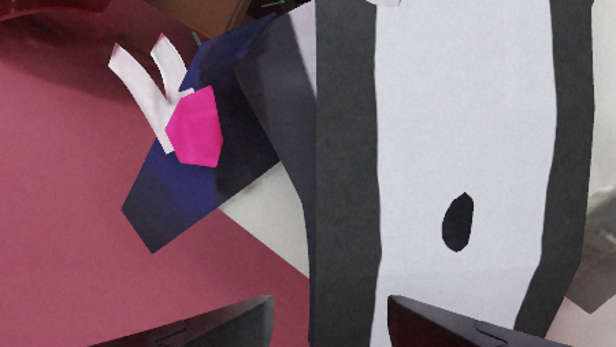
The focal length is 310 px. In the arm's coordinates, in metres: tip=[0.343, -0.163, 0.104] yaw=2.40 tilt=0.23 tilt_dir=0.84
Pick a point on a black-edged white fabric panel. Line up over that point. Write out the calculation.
Black-edged white fabric panel: at (415, 92)
Where the gripper would land: (330, 292)
Error right in the picture ≈ 0.028 m
Error up in the picture ≈ 0.065 m
Picture right, in the arm's axes = (cos(yaw), sin(yaw)) = (cos(2.40), sin(2.40)) = (-0.737, 0.675)
Picture up, in the arm's axes = (-sin(yaw), cos(yaw)) = (-0.675, -0.737)
Move = error right · picture right + error up · picture up = 0.028 · (-0.737, 0.675) + 0.065 · (-0.675, -0.737) = (-0.065, -0.029) m
Goal = tip + move = (0.343, -0.163) + (-0.065, -0.029) = (0.278, -0.192) m
Distance to move = √((-0.065)² + (-0.029)²) = 0.071 m
Already lined up (within 0.02 m)? 0.071 ≥ 0.02, so no
